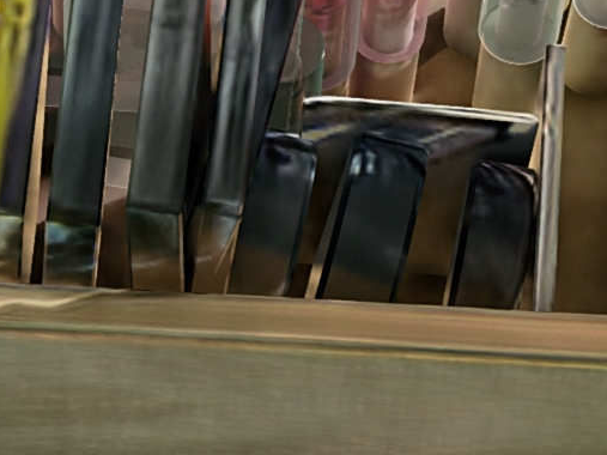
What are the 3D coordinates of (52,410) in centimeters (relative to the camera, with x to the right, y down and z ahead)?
(-5.1, 3.7, 52.0)

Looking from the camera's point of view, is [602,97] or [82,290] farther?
[602,97]

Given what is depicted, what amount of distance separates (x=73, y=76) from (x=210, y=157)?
31mm

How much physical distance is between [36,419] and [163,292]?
53 millimetres

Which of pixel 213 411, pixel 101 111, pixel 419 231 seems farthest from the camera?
pixel 419 231

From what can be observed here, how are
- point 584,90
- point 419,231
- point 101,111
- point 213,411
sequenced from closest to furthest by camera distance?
point 101,111, point 213,411, point 419,231, point 584,90

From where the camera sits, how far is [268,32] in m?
0.494

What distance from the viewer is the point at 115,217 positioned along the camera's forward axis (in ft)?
1.940

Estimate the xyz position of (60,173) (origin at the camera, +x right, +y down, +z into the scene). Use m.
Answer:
(-0.045, -0.010, 0.474)

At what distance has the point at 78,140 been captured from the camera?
1.566ft

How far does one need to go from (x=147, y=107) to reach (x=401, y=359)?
0.069 meters

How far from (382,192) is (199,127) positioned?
4.6 centimetres

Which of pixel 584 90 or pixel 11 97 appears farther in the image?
pixel 584 90

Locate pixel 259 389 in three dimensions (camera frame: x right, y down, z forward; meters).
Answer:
(-0.009, 0.032, 0.507)

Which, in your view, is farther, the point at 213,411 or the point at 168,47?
the point at 213,411

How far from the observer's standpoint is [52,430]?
0.530 meters

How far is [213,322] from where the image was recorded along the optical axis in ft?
1.598

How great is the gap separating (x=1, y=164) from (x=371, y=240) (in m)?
0.087

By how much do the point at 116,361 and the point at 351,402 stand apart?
0.161 feet

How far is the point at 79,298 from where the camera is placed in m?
0.488

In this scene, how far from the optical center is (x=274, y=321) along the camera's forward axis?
19.21 inches

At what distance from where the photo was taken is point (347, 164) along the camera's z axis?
1.765 feet

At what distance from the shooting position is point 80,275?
48.8 centimetres
